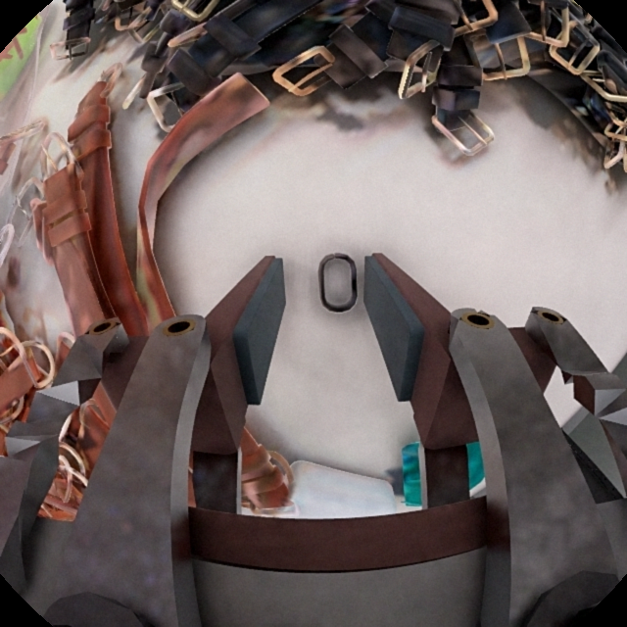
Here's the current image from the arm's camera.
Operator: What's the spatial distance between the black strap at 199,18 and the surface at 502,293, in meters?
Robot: In the real scene, the black strap at 199,18 and the surface at 502,293 are separated by 0.185m, point to point.
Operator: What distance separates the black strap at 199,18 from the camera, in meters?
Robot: The black strap at 199,18 is at a depth of 0.058m.
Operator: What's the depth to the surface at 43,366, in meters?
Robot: From the viewpoint of this photo, the surface at 43,366 is 0.146m away.
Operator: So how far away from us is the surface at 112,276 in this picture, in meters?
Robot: Relative to the camera, the surface at 112,276 sits at a depth of 0.110m.
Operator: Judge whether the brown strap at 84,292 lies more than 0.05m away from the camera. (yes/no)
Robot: yes
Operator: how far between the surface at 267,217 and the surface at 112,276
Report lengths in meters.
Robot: The distance of the surface at 267,217 from the surface at 112,276 is about 0.081m.
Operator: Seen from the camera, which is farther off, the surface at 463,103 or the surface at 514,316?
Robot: Seen from the camera, of the surface at 463,103 and the surface at 514,316 the further one is the surface at 514,316.
